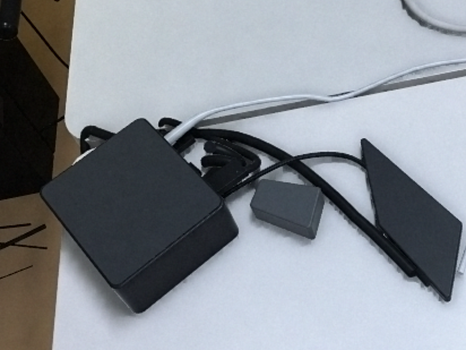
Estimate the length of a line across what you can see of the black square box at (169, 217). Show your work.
Actual size ≈ 13.4 cm
Edge pixels: (108, 139), (204, 262)
Size in pixels = √((204 − 108)² + (262 − 139)²) = 156 px
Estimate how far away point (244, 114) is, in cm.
76.0
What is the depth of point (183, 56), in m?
0.810
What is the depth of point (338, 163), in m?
0.706
